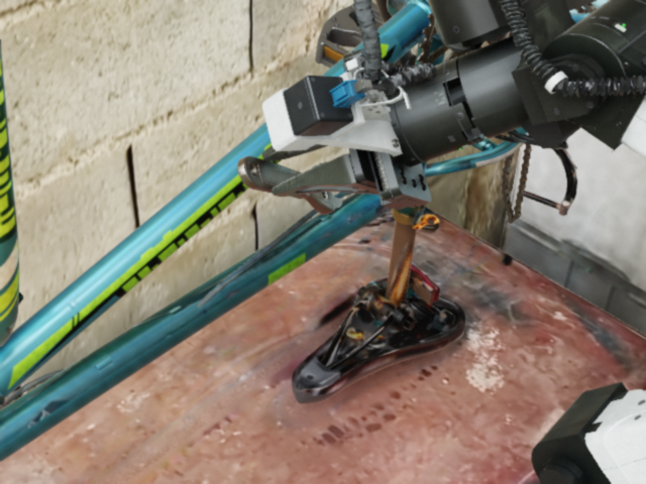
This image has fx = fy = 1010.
Q: Tell me the distance from the viewpoint to the spot at pixel (508, 386).
(1) 1.23 m (2) 2.13 m
A: (1) 1.23 m
Q: Does the spot at pixel (375, 354) appear deeper in the image than the bike chain at (506, 171)?
(1) Yes (2) No
A: (2) No
Q: Judge whether the spot at pixel (22, 130) lies more than 0.5 m away from the camera.
(1) No (2) Yes
A: (2) Yes
Q: Could you estimate how much farther the spot at pixel (262, 237) is from the camera than the spot at pixel (545, 452)?
(1) 3.81 m (2) 1.74 m (3) 8.35 m (4) 0.79 m
A: (4) 0.79 m
